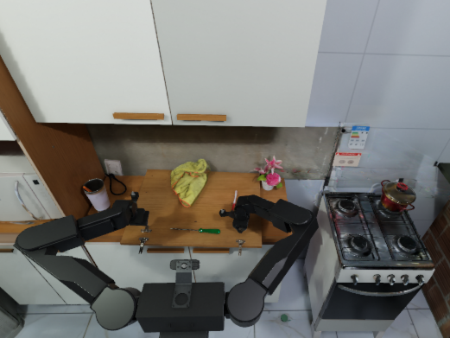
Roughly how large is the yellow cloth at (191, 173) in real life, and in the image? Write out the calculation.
Physical size ≈ 24.5 cm
Edge pixels: (178, 196), (200, 159)
Size in the image = sqrt((200 - 178)^2 + (196 - 159)^2) = 43 px
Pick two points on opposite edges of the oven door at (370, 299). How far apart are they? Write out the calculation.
Physical size ≈ 46.8 cm
Edge pixels: (326, 299), (411, 299)
Size in the image = 411 - 326 = 85 px
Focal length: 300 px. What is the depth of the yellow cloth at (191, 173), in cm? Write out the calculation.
Distance = focal length * physical size / size in the image = 300 * 24.5 / 43 = 170.9 cm
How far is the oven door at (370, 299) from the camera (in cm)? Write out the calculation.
Distance = focal length * physical size / size in the image = 300 * 46.8 / 85 = 165.2 cm
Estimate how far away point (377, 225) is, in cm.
161.6
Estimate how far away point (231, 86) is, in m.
1.069
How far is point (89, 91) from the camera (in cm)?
106.6
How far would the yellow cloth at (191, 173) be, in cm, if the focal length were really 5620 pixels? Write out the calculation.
Distance = focal length * physical size / size in the image = 5620 * 24.5 / 43 = 3202.1 cm
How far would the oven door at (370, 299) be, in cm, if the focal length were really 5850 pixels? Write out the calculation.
Distance = focal length * physical size / size in the image = 5850 * 46.8 / 85 = 3220.9 cm
